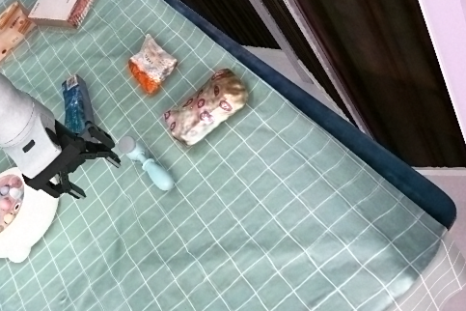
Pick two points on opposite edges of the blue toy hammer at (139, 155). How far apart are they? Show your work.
Actual size ≈ 13.0 cm
Opposite edges: (121, 138), (172, 185)
Size in the image = sqrt((172 - 121)^2 + (185 - 138)^2) = 69 px
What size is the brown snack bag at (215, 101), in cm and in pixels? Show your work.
Actual size ≈ 15.7 cm
Opposite edges: (172, 136), (241, 81)
Size in the image = sqrt((241 - 172)^2 + (136 - 81)^2) = 88 px
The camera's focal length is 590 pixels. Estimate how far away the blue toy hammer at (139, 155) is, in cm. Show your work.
Distance = focal length * actual size / size in the image = 590 * 13.0 / 69 = 111.2 cm
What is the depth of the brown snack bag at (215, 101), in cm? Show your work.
Distance = focal length * actual size / size in the image = 590 * 15.7 / 88 = 105.3 cm
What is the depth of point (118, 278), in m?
1.030
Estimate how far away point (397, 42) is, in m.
1.046
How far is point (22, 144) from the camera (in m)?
0.847
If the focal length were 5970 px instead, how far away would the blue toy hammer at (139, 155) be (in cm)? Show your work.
Distance = focal length * actual size / size in the image = 5970 * 13.0 / 69 = 1124.8 cm
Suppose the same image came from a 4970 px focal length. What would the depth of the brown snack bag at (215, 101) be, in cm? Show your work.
Distance = focal length * actual size / size in the image = 4970 * 15.7 / 88 = 886.7 cm
